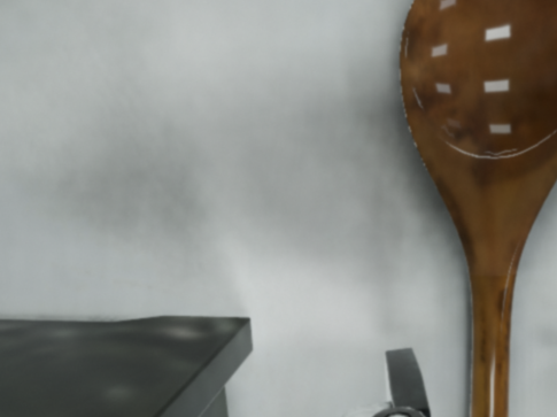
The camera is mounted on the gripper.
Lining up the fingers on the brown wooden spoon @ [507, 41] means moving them 0.4 centimetres to the right and 8.6 centimetres up.
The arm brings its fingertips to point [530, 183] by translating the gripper 1.1 centimetres to the right, 5.1 centimetres up and 1.2 centimetres forward.
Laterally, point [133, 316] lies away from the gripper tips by 10.9 centimetres to the left.
